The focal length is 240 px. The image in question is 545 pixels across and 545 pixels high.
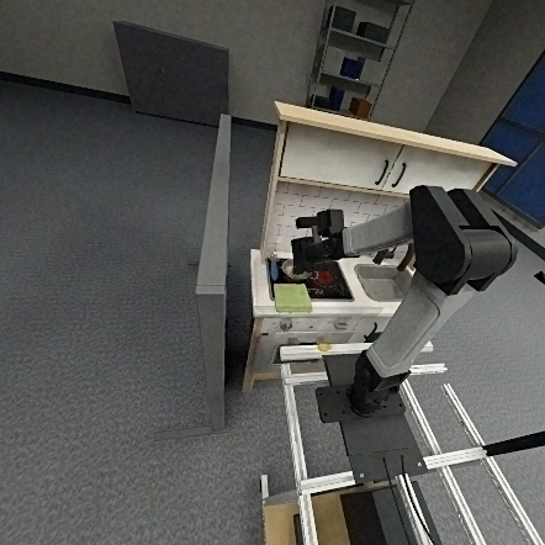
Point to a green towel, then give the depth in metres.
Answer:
[299,294], 0.716 metres

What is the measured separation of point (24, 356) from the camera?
3.614 ft

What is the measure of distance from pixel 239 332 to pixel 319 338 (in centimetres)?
64.3

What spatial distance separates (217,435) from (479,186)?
128.8 centimetres

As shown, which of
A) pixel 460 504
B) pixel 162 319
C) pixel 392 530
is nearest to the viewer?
pixel 460 504

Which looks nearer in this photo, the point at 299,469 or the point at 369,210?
the point at 299,469

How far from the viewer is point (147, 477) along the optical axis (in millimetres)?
846

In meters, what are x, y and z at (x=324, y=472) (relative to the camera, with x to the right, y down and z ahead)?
(0.222, 0.826, 0.905)

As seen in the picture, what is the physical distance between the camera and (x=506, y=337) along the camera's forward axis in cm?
158.6

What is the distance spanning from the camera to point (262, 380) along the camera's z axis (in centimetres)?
114.8

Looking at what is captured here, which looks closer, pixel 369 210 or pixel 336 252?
pixel 336 252

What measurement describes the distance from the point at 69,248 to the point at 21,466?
119.4 cm

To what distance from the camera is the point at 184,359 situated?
1.18 metres

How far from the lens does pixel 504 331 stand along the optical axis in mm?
1630

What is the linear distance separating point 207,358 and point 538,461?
1.72 metres

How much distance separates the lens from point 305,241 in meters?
0.66

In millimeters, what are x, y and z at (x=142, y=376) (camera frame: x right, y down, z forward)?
(-583, 482, 1097)

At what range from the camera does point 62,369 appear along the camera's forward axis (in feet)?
3.55
